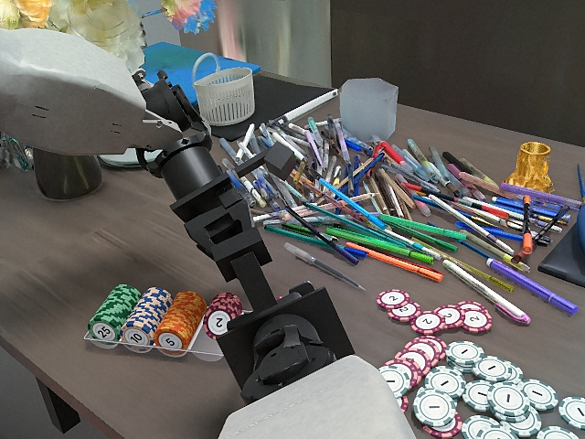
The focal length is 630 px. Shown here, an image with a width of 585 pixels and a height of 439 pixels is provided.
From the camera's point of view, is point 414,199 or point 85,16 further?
point 414,199

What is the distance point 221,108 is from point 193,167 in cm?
58.0

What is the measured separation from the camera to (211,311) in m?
0.712

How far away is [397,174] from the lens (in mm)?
1014

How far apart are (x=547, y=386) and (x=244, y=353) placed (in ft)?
1.036

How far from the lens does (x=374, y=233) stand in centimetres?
86.3

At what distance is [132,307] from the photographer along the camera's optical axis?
0.725 m

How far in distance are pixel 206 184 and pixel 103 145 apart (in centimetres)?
11.5

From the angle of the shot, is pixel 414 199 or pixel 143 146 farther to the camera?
pixel 414 199

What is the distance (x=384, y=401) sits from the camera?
27.7 cm

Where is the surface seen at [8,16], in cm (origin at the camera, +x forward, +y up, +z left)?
(81.3, 26.3, 36.8)

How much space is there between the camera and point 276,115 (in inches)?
49.79

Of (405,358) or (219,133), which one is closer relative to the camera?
(405,358)

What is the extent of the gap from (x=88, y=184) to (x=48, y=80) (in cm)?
46.8

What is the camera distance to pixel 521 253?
0.795 meters

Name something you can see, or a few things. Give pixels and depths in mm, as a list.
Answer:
- white pen (509, 310): 721 mm
- clear plastic chip tray (205, 354): 672 mm
- white poker chip (503, 394): 605 mm
- white slotted basket (213, 107): 1206 mm

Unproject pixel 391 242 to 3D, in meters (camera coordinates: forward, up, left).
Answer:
(0.854, -0.032, -0.135)

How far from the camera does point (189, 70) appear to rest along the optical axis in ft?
4.956
